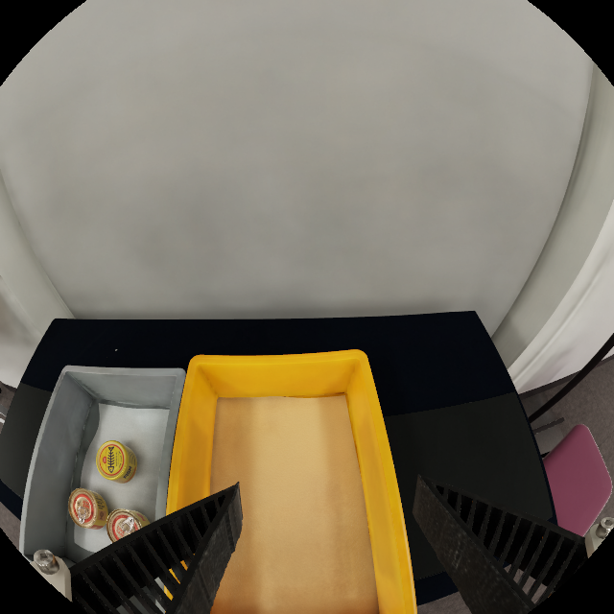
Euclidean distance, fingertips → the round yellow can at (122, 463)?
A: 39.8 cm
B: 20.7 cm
A
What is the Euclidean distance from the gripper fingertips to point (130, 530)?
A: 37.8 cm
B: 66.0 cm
A
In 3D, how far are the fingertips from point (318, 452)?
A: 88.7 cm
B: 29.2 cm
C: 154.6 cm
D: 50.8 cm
B
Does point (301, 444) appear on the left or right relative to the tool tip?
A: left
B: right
A
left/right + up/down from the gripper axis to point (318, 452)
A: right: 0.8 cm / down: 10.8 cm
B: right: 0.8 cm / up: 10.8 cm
A
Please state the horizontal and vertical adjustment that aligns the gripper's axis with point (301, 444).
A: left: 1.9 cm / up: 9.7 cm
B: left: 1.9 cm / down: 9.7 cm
B
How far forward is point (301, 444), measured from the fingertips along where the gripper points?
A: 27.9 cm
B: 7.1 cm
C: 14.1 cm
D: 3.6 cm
A
